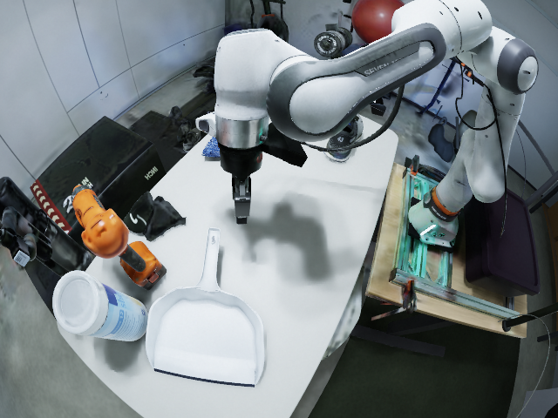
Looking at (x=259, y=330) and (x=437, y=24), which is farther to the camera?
(x=259, y=330)

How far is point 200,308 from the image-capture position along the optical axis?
47.9cm

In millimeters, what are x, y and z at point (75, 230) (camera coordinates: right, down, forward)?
(-1035, 109, 924)

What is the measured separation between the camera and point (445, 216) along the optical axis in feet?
2.095

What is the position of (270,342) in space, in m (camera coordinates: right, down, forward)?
(-0.018, 0.284, 0.460)

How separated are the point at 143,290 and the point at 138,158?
36.96 inches

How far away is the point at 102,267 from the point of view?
0.491 metres

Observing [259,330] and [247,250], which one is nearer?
[259,330]

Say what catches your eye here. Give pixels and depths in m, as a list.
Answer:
- black cloth (159, 223): 0.567 m
- black glove (137, 225): 0.543 m
- white dustpan (180, 343): 0.431 m
- adjustable dumbbell (336, 44): 0.906 m

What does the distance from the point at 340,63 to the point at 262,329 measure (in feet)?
1.499

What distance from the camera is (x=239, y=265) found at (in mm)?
547

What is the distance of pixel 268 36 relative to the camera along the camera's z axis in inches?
10.46

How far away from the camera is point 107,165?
3.642 ft

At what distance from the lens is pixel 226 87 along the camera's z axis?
298 mm

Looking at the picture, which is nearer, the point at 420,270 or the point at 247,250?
the point at 247,250

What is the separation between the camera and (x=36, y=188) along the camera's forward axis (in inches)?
38.41

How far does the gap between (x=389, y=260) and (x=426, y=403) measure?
4.122ft

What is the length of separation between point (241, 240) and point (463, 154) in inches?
25.76
